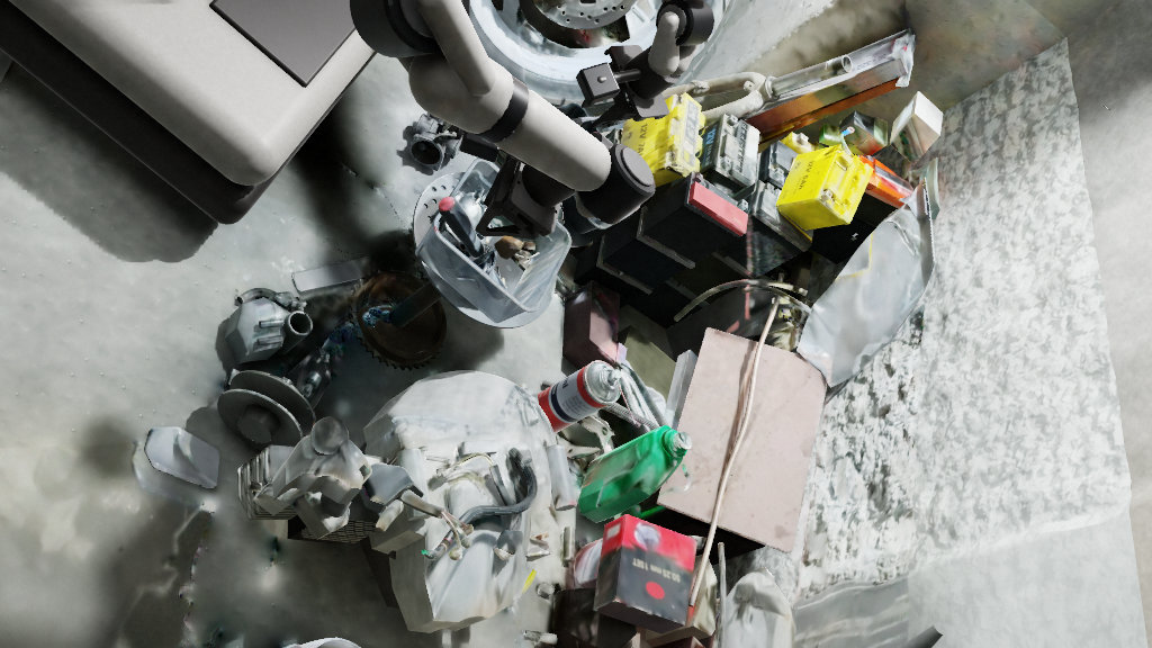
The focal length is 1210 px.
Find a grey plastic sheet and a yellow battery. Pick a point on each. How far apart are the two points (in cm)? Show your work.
Grey plastic sheet: at (887, 284), depth ≈ 184.7 cm
Yellow battery: at (810, 203), depth ≈ 177.4 cm
Difference in the image plane ≈ 17.5 cm
Depth difference = 184.7 - 177.4 = 7.3 cm
Total distance = √(difference in the image plane² + depth difference²) = √(17.5² + 7.3²) = 19.0 cm
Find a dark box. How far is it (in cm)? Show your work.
Position in the image: (582, 314)
Edge pixels: (563, 325), (617, 324)
Span in the image = √((617 - 563)² + (325 - 324)²) = 54 px
Physical span ≈ 8.7 cm
Depth = focal length · physical span / span in the image = 1210 · 8.7 / 54 = 194.9 cm
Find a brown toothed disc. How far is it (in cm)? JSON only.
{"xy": [402, 329], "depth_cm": 172.2}
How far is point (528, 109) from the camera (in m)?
1.111
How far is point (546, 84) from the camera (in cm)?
203.1
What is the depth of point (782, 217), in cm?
182.6
